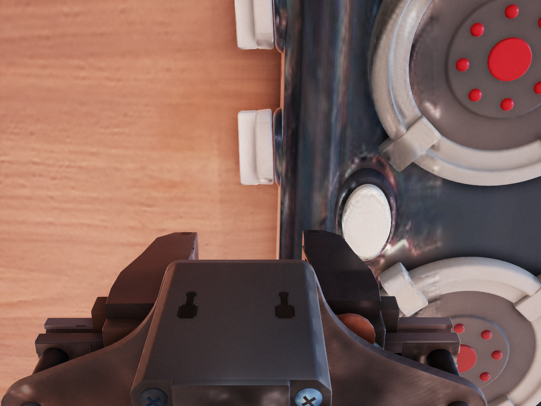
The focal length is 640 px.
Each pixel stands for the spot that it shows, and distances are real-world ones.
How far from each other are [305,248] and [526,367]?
0.393 ft

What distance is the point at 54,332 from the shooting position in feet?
0.517

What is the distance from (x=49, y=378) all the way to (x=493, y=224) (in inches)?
6.04

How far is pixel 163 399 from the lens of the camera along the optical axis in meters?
0.092

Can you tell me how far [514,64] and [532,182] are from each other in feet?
0.146

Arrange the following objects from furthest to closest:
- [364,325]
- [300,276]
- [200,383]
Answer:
[364,325] → [300,276] → [200,383]

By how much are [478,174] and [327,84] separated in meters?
0.057

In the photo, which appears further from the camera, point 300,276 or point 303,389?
point 300,276

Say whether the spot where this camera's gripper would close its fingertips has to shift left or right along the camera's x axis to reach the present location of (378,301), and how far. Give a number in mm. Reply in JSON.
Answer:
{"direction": "right", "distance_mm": 31}

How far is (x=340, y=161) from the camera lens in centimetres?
20.9

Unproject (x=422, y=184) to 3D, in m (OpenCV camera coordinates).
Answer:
(0.051, -0.006, 0.213)

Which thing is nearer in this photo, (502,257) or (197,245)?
(197,245)

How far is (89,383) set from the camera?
13.3cm

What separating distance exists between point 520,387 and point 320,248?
12.2 centimetres

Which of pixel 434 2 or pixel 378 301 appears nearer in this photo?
pixel 378 301

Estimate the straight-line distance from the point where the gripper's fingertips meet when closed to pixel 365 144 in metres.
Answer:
0.053

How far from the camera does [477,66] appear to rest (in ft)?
0.624

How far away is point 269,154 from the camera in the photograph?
21.4 centimetres

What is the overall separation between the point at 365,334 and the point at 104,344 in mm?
60

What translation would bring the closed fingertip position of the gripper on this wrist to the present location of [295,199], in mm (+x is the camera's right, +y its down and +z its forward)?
(15, -18, 23)

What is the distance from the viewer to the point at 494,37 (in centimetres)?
18.7

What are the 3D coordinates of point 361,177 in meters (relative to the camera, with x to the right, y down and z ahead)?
(0.030, -0.008, 0.208)

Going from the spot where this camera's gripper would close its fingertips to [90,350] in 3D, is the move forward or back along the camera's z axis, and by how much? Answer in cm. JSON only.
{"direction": "back", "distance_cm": 4.5}

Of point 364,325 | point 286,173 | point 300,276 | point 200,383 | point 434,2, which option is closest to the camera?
point 200,383

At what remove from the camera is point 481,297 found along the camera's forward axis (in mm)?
228

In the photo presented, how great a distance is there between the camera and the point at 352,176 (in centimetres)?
21.1

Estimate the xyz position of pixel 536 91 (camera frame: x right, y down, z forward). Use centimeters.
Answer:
(8.0, -3.4, 19.3)
